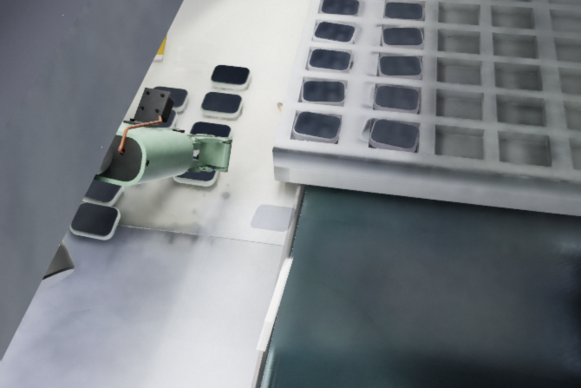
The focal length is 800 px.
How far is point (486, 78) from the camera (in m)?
0.872
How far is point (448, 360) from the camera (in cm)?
69.2
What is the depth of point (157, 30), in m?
0.528
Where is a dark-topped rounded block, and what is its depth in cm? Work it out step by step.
Pixel: (401, 139)
Edge pixels: (370, 131), (417, 140)
Size in the image = √((417 - 370)² + (140 - 131)²) = 48 px
Real size ≈ 4.8 cm
Depth = focal length × real size / size in the image = 800 × 4.8 / 48 = 80.0 cm
